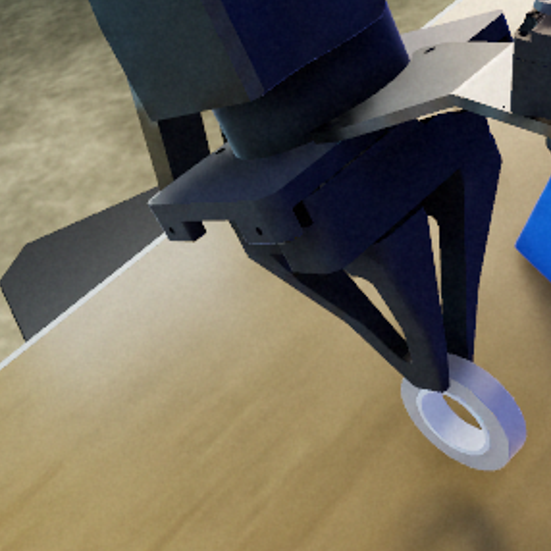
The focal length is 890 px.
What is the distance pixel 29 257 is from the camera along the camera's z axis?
133.8 cm

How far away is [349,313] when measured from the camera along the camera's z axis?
294 millimetres

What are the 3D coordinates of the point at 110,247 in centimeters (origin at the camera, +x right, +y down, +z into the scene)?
(-24.6, -4.2, 132.5)

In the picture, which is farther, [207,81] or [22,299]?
[22,299]

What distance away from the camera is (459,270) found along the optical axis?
0.910 ft

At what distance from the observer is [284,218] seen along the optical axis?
223 mm

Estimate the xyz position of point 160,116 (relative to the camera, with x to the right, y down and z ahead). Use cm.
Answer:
(-3.3, -4.5, 25.8)

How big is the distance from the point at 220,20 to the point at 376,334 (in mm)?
122

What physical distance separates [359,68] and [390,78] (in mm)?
11

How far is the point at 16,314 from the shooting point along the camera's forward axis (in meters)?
1.244

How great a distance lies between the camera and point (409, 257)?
0.250m

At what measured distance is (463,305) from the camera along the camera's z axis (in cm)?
28.5

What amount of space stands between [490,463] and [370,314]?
2.67 inches

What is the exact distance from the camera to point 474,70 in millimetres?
218

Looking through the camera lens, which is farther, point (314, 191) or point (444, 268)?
point (444, 268)

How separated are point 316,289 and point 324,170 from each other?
0.070 meters

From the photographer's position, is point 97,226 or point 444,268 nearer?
point 444,268

